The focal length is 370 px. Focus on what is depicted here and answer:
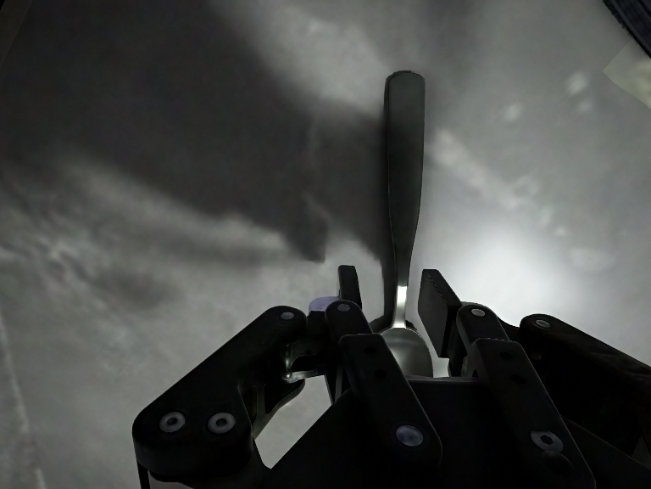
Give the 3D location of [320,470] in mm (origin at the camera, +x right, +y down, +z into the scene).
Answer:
(-1, 42, 69)

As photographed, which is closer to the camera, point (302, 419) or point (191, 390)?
point (191, 390)

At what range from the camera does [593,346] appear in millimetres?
107

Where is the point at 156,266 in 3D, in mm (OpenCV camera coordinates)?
(-87, 12, 194)

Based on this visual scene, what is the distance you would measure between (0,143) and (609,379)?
253 millimetres

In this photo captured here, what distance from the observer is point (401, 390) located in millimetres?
81

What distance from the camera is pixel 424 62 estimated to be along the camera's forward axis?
0.16 metres

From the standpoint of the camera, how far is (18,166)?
178 mm

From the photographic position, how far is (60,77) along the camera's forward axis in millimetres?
165

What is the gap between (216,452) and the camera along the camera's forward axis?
72mm

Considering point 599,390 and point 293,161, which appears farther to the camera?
point 293,161

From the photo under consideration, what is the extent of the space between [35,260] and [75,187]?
0.05 m

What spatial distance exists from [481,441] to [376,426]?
0.077 feet

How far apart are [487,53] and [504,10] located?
0.053ft

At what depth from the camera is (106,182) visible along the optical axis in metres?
0.18

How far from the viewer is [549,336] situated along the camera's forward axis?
11.3 cm

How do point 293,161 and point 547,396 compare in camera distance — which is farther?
point 293,161
